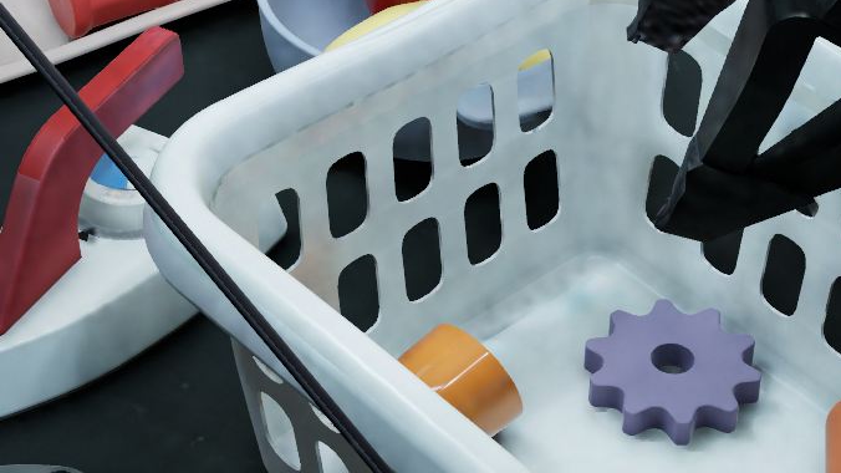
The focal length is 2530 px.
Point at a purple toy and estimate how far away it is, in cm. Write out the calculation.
Pixel: (641, 347)
Edge pixels: (584, 355), (760, 388)
Span in pixels = √((760 − 584)² + (388 − 355)²) = 179 px
Real span ≈ 5.4 cm
Distance from the camera = focal length × real span / span in pixels = 2530 × 5.4 / 179 = 76.3 cm
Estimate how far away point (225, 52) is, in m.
0.906
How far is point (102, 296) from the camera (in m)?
0.767
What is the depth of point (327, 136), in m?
0.716
